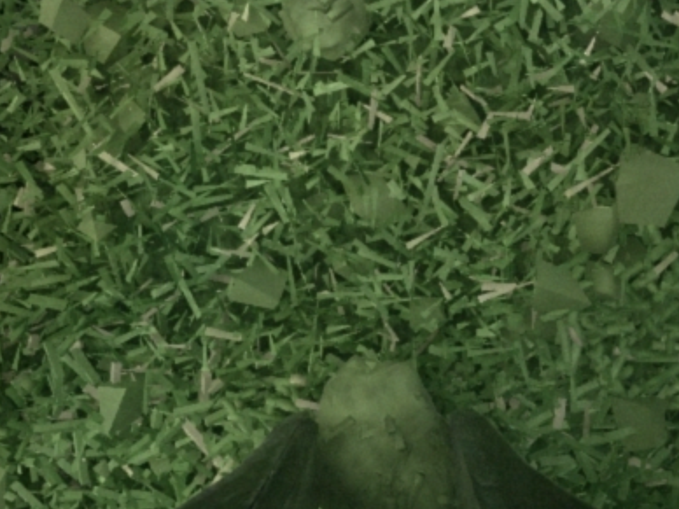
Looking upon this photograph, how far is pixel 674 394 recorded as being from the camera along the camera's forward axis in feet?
0.470

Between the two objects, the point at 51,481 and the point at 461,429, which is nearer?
the point at 461,429

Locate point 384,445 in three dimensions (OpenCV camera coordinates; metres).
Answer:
(0.008, 0.034, 0.133)

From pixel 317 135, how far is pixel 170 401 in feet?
0.209

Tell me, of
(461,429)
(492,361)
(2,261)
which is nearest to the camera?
(461,429)

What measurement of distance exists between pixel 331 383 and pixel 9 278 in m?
0.075

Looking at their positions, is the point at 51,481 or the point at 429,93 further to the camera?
the point at 51,481

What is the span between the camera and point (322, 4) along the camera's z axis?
130 millimetres

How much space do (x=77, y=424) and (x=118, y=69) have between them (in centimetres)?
7.2

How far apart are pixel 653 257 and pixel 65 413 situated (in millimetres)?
124

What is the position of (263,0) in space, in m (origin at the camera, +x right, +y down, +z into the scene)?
(-0.013, -0.045, 0.135)

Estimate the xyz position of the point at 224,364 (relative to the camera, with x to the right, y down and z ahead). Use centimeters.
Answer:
(-2.3, 2.2, 15.2)

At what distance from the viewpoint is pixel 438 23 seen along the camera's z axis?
0.434ft

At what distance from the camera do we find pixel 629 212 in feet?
0.437

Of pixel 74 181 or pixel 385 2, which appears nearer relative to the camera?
pixel 385 2

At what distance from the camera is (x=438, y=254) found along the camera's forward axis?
5.56 inches

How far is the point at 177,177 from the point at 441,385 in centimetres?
6.6

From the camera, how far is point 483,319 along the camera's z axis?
0.154 metres

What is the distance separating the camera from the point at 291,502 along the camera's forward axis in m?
0.105

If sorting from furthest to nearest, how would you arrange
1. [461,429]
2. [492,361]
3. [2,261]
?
[2,261] > [492,361] > [461,429]

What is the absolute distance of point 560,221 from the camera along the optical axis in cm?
14.2

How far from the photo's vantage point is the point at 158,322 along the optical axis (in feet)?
0.523

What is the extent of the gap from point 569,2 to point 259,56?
59 mm
